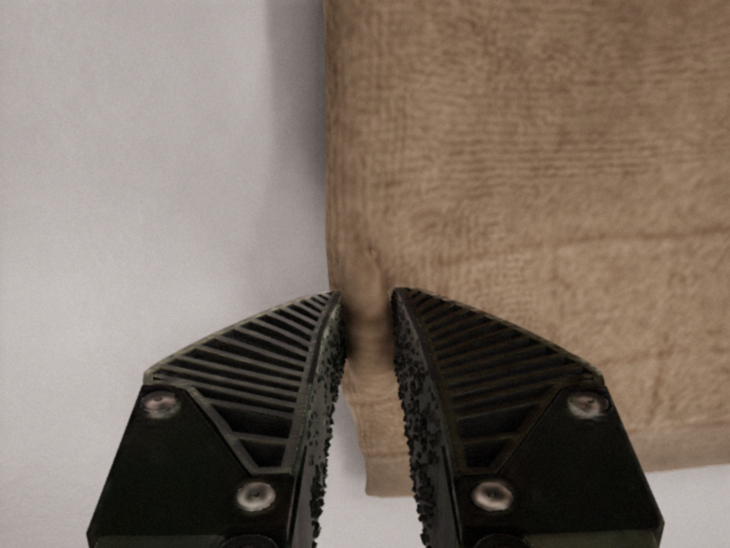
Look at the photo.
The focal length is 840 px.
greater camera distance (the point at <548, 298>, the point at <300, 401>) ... point at <548, 298>
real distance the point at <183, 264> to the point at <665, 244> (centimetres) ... 11.3
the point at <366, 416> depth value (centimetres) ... 20.3
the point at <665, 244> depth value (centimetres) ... 19.9
